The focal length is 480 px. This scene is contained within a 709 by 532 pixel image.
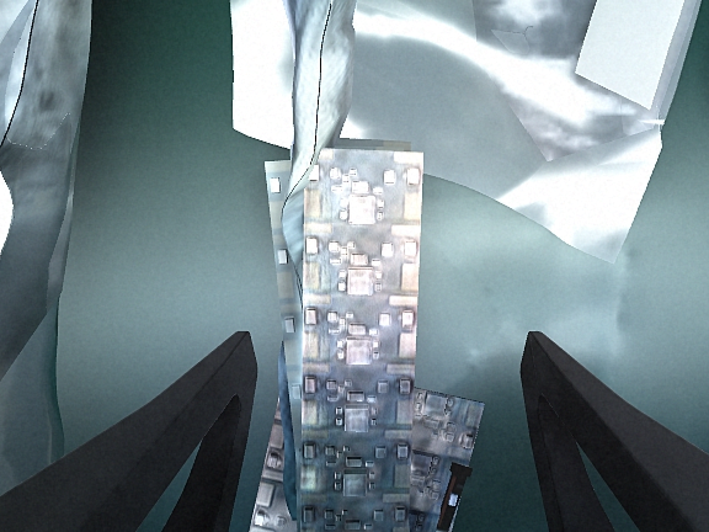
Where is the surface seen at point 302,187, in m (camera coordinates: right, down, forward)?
(-0.016, -0.024, 0.148)

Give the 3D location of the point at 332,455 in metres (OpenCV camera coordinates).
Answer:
(-0.007, 0.062, 0.159)

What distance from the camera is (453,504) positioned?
0.173m

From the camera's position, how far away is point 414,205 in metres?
0.149

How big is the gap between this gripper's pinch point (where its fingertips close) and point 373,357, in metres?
0.038

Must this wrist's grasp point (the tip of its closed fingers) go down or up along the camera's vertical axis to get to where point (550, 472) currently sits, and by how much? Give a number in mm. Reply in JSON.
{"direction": "down", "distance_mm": 23}

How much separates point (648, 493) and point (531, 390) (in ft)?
0.156

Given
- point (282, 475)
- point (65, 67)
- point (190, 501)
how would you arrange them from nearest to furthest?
point (190, 501) < point (65, 67) < point (282, 475)

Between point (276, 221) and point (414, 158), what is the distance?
47mm

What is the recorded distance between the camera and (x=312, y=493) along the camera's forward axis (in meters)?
0.161

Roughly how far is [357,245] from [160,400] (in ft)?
0.260

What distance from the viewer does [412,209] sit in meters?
0.149

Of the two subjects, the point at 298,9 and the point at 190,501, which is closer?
the point at 190,501

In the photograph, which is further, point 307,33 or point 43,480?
point 307,33

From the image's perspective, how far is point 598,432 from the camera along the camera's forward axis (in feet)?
0.249

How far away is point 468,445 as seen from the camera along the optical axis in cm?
17.1

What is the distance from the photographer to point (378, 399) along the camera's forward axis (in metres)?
0.157

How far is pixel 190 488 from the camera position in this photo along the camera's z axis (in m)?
0.102

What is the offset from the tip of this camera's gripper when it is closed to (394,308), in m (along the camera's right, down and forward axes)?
(0.004, -0.007, 0.035)

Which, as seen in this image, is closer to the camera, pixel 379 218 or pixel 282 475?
pixel 379 218

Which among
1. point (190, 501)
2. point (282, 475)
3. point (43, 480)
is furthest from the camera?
point (282, 475)

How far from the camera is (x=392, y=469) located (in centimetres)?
16.0

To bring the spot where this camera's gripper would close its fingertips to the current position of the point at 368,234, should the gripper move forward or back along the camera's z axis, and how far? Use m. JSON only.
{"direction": "forward", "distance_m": 0.032}

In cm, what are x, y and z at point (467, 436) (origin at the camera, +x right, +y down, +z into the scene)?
(4.1, 6.1, 17.1)

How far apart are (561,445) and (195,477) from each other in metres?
0.077

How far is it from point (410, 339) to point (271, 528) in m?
0.090
